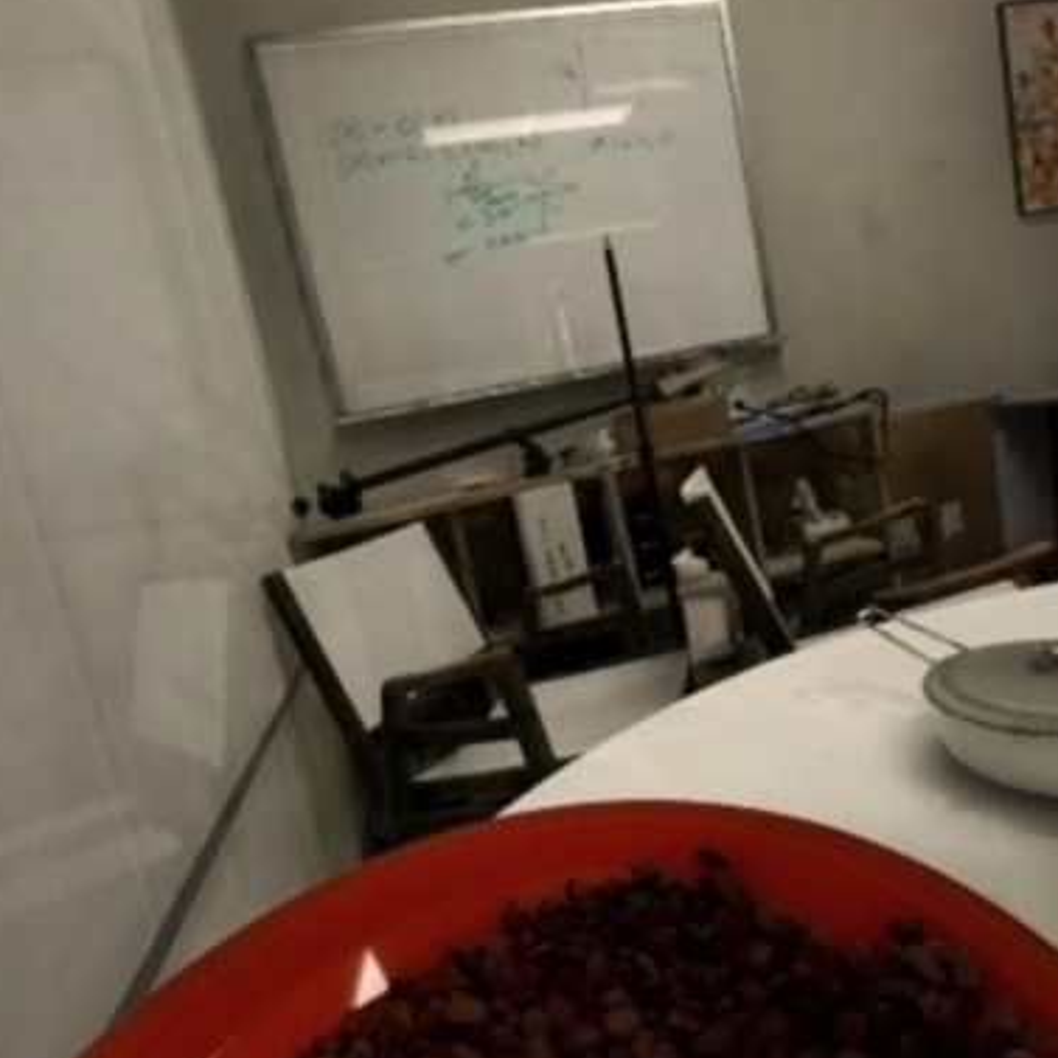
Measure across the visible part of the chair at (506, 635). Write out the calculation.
Real size ≈ 60.4 cm
Edges: (334, 718), (630, 576)
Size in pixels = √((630 − 334)² + (718 − 576)²) = 328 px
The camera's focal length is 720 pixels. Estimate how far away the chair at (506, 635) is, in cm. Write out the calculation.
Depth = focal length × real size / size in pixels = 720 × 60.4 / 328 = 132.6 cm
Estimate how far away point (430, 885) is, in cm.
25.0
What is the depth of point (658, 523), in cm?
144.8
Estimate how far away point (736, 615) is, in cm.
175.8
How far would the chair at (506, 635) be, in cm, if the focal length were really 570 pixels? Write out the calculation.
Depth = focal length × real size / size in pixels = 570 × 60.4 / 328 = 105.0 cm
